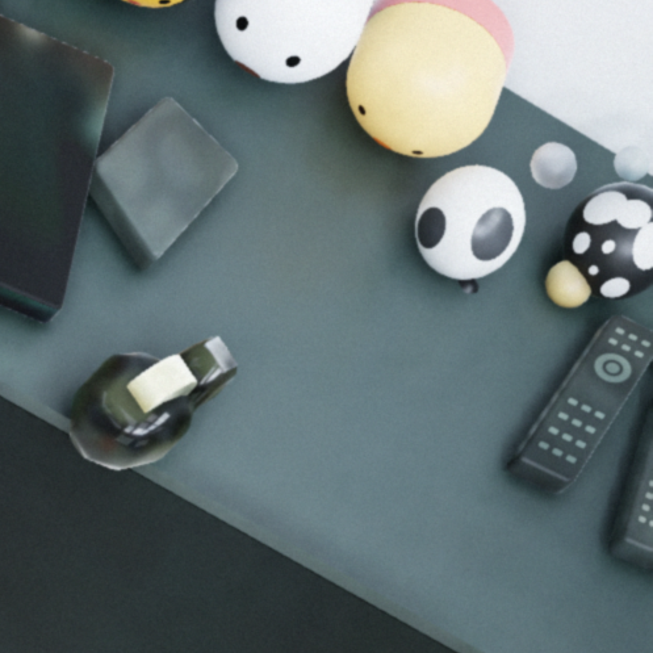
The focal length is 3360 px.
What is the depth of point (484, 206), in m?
2.24
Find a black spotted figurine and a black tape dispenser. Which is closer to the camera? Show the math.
Black spotted figurine: pixel (591, 243), depth ≈ 229.2 cm
Black tape dispenser: pixel (132, 425), depth ≈ 205.6 cm
Comparison: 205.6 < 229.2
Closer: black tape dispenser
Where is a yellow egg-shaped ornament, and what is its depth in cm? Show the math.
Position in the image: (415, 108)
Endpoints: (398, 152), (450, 9)
Span in pixels = √((450 - 398)² + (152 - 9)²) = 152 px
Real span ≈ 10.3 cm
Depth = focal length × real span / span in pixels = 3360 × 10.3 / 152 = 227.7 cm
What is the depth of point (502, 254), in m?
2.25
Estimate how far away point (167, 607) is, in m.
2.23
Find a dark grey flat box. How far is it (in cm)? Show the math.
Position in the image: (160, 195)
Endpoints: (115, 143), (193, 219)
Span in pixels = √((193 - 115)² + (219 - 143)²) = 109 px
Real span ≈ 7.0 cm
Depth = focal length × real span / span in pixels = 3360 × 7.0 / 109 = 215.8 cm
